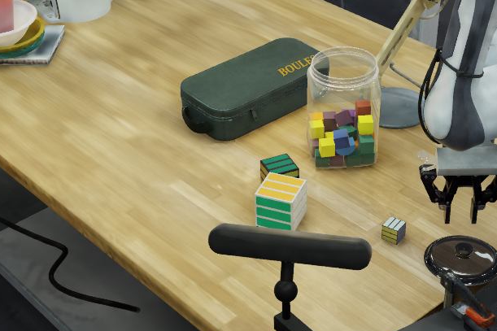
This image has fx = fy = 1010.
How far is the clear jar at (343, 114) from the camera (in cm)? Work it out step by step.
Real size ≈ 22.3 cm
Edge pixels: (343, 46), (343, 167)
Apparent size = 167 − 46 = 121 px
Distance from the camera = focal length × real size / apparent size = 1010 × 22.3 / 121 = 186.1 cm
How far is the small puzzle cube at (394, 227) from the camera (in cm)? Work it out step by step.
Real size ≈ 4.1 cm
Edge pixels: (389, 241), (398, 218)
Apparent size = √((398 − 389)² + (241 − 218)²) = 25 px
Distance from the camera = focal length × real size / apparent size = 1010 × 4.1 / 25 = 165.6 cm
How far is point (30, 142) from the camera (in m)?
2.014
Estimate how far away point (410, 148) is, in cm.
191.1
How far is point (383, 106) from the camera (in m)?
2.018
